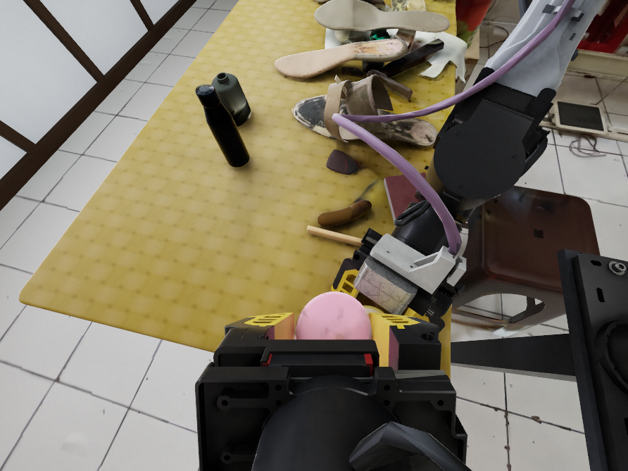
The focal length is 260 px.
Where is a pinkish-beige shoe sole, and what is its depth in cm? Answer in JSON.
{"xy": [319, 65], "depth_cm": 47.6}
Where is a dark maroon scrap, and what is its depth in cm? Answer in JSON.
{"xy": [348, 165], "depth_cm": 38.9}
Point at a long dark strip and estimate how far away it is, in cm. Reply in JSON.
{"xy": [416, 60], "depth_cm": 48.0}
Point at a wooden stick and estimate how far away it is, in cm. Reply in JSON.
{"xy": [329, 234], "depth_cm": 33.1}
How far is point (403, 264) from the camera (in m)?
0.20
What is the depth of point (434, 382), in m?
0.10
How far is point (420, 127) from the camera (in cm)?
40.8
